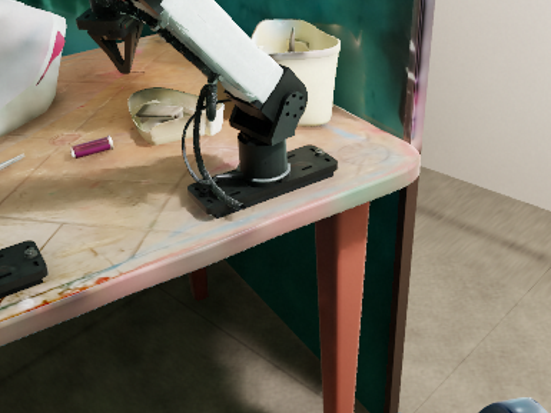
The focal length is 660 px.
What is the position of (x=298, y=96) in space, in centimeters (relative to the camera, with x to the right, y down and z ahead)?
(2.8, -13.3, 80.3)

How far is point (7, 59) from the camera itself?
1156mm

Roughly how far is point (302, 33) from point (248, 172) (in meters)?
0.374

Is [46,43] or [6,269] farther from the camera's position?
[46,43]

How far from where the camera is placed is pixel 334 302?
3.470ft

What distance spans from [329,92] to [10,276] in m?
0.537

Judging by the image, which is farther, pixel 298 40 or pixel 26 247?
pixel 298 40

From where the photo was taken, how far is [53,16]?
3.984ft

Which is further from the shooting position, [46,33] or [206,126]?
[46,33]

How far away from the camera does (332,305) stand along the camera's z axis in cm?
106.4

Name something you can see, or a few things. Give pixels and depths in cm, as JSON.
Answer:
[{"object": "purple thread spool", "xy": [108, 143], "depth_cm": 98.0}]

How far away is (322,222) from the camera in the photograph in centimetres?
99.8

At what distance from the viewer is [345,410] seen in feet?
3.986

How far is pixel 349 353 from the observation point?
44.73 inches

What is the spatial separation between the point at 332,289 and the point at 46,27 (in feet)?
2.281

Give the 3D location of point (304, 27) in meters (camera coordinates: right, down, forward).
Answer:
(0.048, -0.298, 1.107)

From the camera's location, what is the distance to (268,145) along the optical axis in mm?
820

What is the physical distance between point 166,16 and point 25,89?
1.658 feet
